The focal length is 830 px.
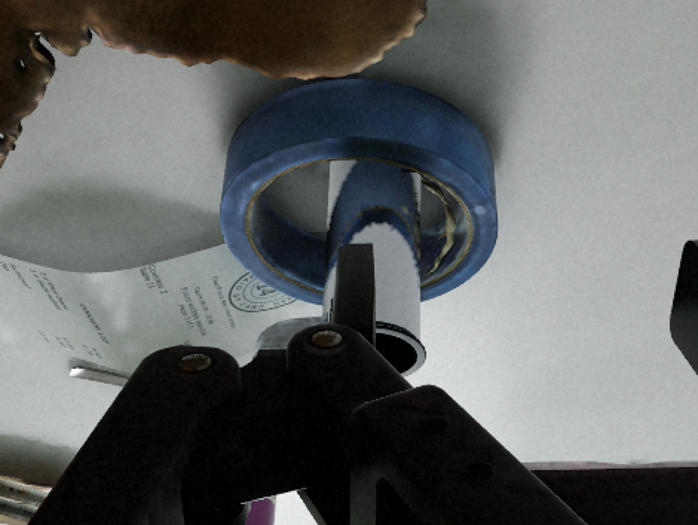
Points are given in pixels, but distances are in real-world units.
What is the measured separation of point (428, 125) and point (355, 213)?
0.114 ft

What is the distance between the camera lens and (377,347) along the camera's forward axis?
0.863 ft

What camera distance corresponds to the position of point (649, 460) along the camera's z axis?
0.496 m

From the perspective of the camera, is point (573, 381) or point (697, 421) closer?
point (573, 381)

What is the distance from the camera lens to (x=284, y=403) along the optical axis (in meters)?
0.116

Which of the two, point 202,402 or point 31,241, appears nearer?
point 202,402

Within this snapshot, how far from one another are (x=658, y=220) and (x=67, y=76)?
216mm

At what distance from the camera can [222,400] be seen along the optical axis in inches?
4.33

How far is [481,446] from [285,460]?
38 millimetres

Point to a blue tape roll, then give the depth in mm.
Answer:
(450,250), 302 mm

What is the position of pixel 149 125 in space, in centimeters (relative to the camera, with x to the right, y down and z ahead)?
(-6.7, -4.6, 28.4)

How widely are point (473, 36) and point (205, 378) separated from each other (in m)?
0.169

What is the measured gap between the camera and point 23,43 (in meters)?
0.194

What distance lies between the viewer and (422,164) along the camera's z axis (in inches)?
10.04

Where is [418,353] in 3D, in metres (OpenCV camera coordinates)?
(0.020, 0.027, 0.242)

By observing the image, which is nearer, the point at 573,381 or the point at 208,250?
the point at 208,250

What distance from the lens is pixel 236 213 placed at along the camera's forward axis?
0.278 metres

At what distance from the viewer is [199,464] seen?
0.114 metres
